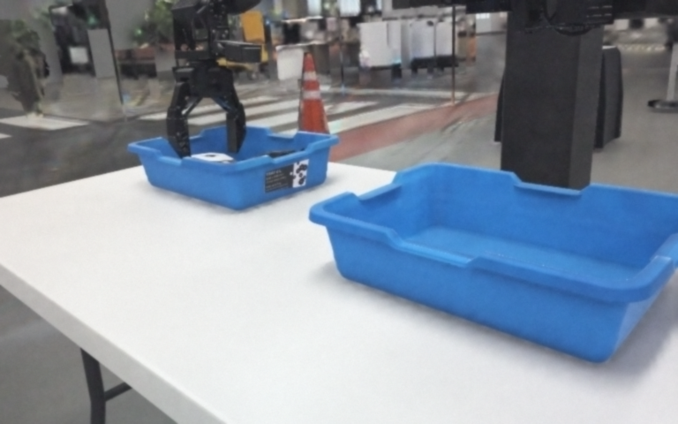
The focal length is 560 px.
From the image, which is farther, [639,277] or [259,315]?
[259,315]

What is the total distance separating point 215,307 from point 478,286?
0.825ft

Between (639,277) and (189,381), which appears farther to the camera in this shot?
(189,381)

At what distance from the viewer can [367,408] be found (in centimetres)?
38.5

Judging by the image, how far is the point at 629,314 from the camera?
0.406 metres

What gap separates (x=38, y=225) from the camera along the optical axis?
2.700ft

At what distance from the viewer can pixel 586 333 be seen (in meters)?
0.404

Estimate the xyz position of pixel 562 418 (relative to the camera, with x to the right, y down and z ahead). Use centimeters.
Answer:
(14.7, 13.5, 36.4)

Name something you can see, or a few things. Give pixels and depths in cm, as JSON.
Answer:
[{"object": "blue bin", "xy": [461, 223], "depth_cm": 68.8}]

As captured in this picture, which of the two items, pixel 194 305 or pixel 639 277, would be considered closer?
pixel 639 277

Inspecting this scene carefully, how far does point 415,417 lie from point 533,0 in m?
0.514

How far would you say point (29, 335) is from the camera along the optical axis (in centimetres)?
206.3

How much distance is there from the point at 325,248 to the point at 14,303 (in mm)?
2159

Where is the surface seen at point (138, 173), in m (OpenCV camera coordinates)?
(-0.401, -0.077, 1.107)

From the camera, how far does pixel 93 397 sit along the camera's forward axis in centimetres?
98.6

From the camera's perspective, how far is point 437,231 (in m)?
0.694

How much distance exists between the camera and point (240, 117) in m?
0.975

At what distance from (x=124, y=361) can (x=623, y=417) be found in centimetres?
39.1
